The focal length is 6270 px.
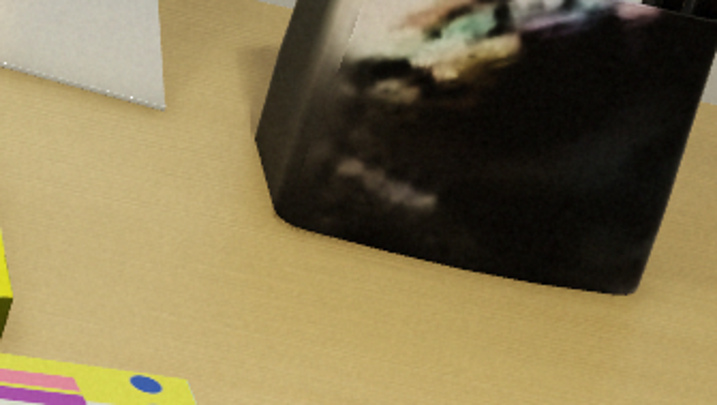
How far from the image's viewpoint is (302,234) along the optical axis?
2976mm

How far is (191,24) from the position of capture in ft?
10.34

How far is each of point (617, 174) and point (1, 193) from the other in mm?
297

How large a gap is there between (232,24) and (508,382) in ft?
1.13

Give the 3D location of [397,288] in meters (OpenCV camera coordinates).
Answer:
(0.018, 0.040, 2.955)

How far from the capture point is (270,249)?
2.95 m

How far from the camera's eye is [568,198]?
9.787ft

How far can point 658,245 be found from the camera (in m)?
3.08

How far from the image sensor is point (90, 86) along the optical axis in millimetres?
3045

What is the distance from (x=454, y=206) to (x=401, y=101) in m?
0.06

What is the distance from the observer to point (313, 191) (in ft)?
9.74

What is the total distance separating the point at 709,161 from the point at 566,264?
21.1 centimetres

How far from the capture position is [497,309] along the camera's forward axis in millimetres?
2966

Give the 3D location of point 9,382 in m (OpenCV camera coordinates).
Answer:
(-0.151, 0.078, 2.720)

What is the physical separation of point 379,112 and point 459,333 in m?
0.11

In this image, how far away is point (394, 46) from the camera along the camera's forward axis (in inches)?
115.83

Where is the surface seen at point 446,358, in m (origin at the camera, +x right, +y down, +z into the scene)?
(0.041, 0.072, 2.904)

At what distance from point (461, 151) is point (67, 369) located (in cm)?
29.8
